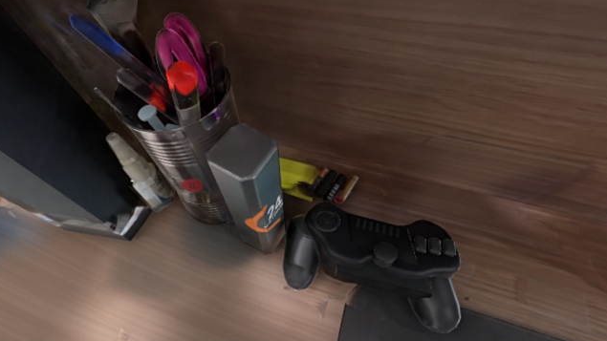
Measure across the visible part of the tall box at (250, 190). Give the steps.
Physical size ≈ 4.7 cm
Edge pixels: (225, 202), (280, 177)
Apparent size = √((280 − 225)² + (202 − 177)²) = 60 px
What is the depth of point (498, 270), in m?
0.276
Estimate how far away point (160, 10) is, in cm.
26.7
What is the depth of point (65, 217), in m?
0.282
